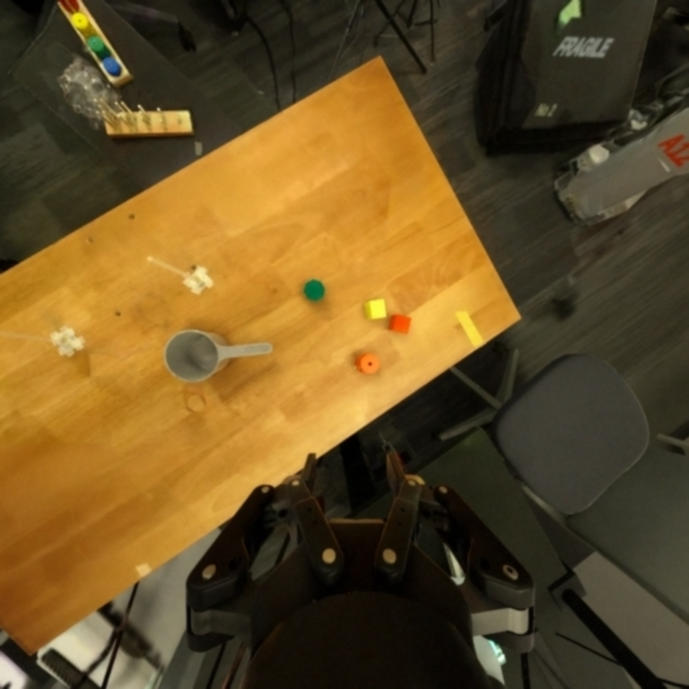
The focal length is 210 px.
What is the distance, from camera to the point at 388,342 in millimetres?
443

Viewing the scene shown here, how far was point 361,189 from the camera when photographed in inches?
16.40

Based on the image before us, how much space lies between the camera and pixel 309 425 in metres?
0.437

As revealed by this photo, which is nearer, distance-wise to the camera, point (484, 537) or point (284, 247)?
point (484, 537)

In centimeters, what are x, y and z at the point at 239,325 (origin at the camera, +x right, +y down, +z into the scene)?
(-20.3, -3.8, 41.0)

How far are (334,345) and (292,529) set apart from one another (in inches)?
12.83

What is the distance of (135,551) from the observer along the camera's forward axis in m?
0.418

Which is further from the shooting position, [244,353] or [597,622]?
[597,622]

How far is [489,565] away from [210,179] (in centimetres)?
58.5

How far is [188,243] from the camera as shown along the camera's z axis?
0.391 m

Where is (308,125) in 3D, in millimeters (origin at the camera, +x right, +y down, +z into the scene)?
(-69, -415, 399)

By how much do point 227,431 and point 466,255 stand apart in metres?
0.611

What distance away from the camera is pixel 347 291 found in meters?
0.427

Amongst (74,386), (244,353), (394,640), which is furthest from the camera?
(74,386)

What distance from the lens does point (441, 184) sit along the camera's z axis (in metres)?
0.432

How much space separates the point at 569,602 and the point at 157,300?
1.029m

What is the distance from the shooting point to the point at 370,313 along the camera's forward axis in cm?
40.8
